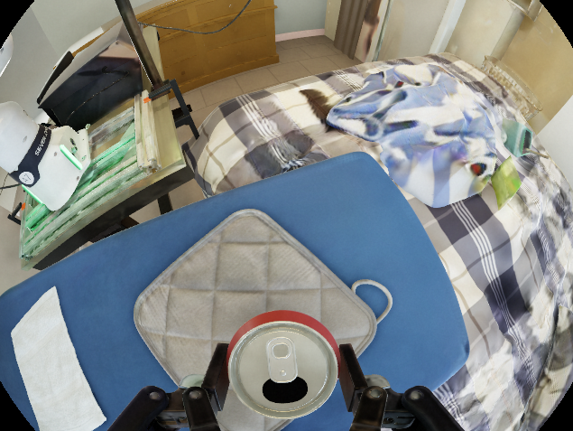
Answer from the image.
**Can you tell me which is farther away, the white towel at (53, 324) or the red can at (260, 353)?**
The white towel is further away.

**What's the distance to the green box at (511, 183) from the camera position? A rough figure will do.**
Maybe 0.37 m.

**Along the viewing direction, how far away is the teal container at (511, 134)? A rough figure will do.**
Approximately 0.51 m.

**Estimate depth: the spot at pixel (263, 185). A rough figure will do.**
0.29 m.

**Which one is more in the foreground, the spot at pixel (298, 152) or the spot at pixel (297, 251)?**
The spot at pixel (297, 251).

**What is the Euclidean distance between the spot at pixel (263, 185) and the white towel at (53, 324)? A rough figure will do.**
That's roughly 0.40 m.

